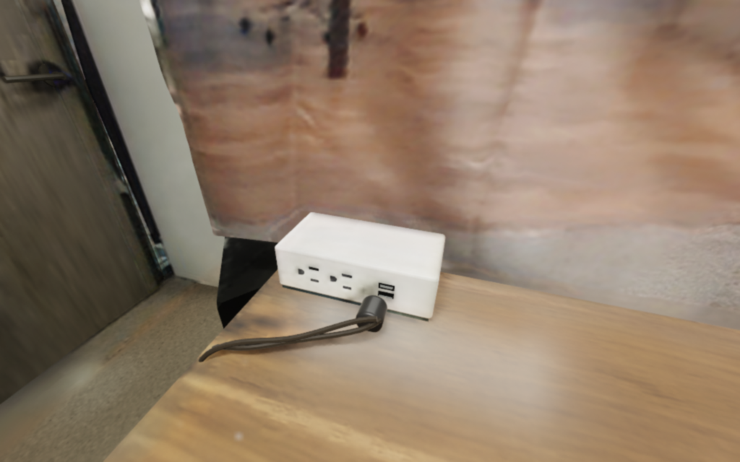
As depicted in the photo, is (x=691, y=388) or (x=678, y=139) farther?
(x=678, y=139)

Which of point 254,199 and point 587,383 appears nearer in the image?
point 587,383

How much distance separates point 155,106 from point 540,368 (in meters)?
1.371

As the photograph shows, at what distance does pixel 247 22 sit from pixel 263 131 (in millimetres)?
103

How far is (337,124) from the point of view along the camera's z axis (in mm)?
331

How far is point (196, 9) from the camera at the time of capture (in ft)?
0.951

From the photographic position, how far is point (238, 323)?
245 mm

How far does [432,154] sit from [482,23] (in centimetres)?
11.0

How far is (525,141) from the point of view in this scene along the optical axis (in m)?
0.274

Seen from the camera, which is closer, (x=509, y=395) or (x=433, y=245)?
(x=509, y=395)

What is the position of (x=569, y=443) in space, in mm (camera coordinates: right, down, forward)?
(116, 123, 177)

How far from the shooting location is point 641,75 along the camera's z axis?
24.0 centimetres

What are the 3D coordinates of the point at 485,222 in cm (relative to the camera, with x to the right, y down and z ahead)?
(11.8, -0.8, 31.1)

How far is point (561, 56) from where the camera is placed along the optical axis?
0.807ft

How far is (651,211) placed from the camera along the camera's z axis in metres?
0.275

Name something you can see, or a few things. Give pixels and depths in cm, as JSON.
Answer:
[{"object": "white power outlet box", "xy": [319, 267], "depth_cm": 25.5}]

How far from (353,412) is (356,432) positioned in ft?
0.037

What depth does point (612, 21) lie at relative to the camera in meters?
0.231
